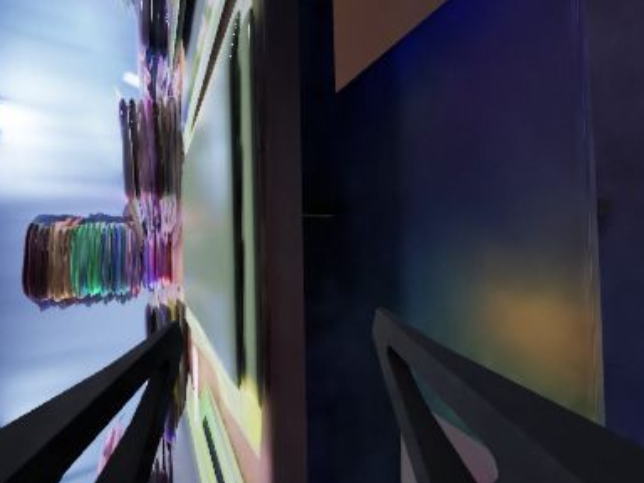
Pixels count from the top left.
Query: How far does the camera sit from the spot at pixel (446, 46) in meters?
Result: 0.358
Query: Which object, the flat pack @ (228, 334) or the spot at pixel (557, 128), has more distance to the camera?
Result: spot at pixel (557, 128)
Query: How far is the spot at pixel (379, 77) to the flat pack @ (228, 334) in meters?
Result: 0.459
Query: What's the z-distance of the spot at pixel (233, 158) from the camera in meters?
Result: 0.168
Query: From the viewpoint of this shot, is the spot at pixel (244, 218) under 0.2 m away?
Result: yes
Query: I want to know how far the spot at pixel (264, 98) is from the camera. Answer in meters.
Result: 0.167
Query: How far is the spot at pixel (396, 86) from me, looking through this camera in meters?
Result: 0.420
